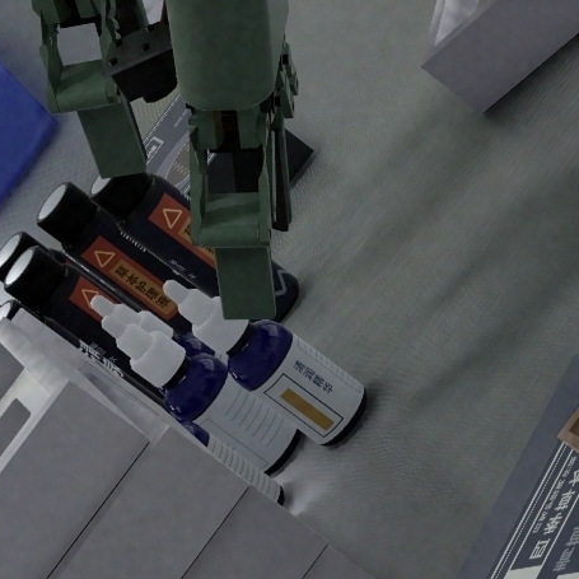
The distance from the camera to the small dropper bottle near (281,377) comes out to 1.7 m.
